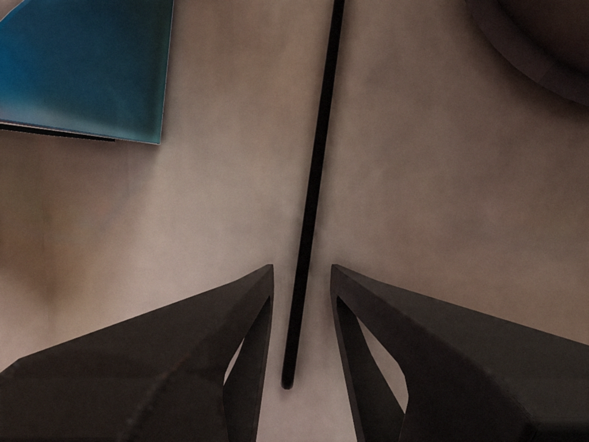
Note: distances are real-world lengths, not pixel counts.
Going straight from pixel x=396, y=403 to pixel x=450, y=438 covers 4.3 cm.
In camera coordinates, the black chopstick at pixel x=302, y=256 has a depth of 9.9 cm.
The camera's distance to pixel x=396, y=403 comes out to 6.1 cm.
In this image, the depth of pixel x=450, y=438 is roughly 2.7 cm.
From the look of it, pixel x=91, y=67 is 7.8 cm from the camera.
